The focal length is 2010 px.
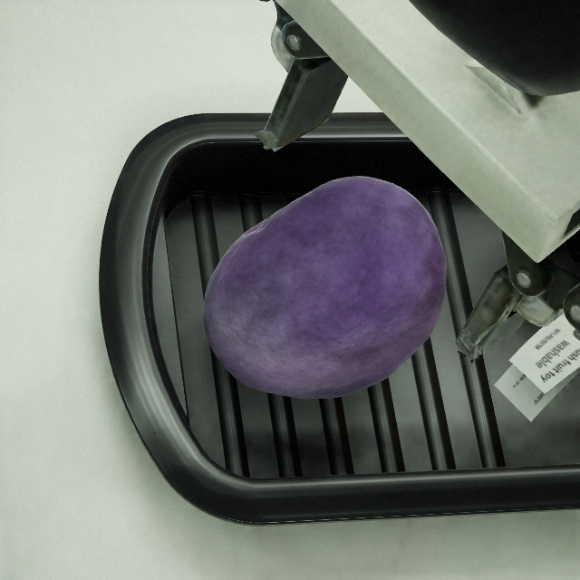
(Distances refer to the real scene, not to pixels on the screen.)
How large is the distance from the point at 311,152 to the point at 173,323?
0.280 feet

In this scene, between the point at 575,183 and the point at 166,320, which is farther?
the point at 166,320

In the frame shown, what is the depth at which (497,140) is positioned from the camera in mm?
406

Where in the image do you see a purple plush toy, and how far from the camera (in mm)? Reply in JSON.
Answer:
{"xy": [285, 319], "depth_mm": 610}

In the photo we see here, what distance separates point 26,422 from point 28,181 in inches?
3.66

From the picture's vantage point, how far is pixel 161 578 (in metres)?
0.633

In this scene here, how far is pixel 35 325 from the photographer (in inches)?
26.36

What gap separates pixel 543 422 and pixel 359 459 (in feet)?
0.221

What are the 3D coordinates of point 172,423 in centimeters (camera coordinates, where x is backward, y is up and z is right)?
(-62.6, -4.2, -3.6)

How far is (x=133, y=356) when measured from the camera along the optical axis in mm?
636

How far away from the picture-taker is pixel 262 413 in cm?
66.5

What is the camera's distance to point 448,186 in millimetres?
725

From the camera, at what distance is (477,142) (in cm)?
40.7

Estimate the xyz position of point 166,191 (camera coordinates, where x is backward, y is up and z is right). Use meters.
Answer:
(-0.683, 0.033, -0.042)

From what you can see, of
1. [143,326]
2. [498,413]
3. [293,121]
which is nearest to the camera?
[293,121]

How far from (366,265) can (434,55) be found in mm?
200

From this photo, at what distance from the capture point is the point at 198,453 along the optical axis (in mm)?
622

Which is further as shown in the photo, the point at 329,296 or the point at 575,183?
the point at 329,296
